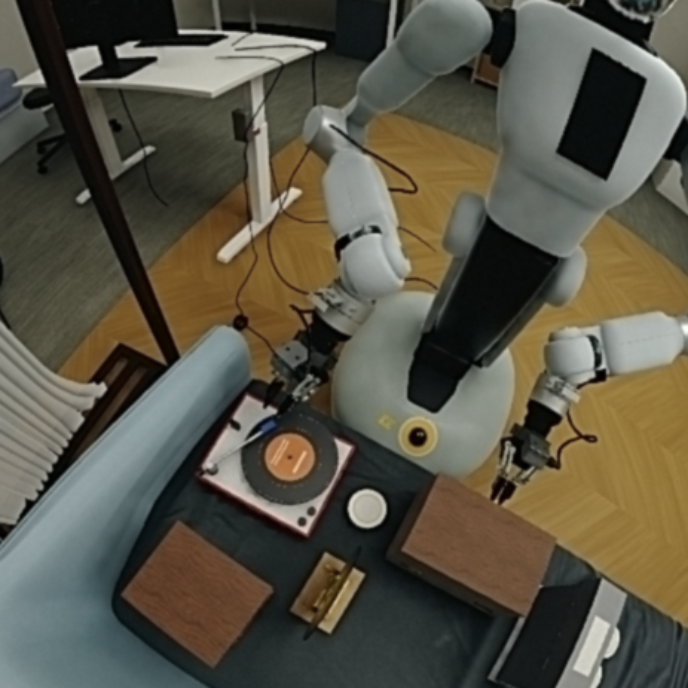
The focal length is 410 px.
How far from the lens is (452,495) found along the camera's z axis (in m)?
0.623

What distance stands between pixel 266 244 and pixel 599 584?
1542 millimetres

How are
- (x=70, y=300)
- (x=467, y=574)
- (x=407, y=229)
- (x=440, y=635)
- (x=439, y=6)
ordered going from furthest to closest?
1. (x=407, y=229)
2. (x=70, y=300)
3. (x=440, y=635)
4. (x=467, y=574)
5. (x=439, y=6)

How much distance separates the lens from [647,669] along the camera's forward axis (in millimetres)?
585

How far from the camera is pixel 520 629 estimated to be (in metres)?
0.608

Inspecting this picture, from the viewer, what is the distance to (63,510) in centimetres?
44.2

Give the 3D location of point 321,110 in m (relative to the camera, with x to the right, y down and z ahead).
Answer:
(-0.022, -0.443, 0.702)

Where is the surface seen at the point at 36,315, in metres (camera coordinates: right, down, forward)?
(-1.214, -0.167, 1.333)

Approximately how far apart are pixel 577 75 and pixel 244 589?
30.66 inches

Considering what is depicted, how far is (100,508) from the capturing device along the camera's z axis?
0.494 m

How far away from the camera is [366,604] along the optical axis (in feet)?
2.069

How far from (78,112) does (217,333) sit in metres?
0.466

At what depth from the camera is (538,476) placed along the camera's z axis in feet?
4.028

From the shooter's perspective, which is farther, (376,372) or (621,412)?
(621,412)

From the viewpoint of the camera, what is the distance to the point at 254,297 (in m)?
1.464

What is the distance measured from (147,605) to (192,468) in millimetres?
357

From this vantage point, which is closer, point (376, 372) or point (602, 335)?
point (602, 335)
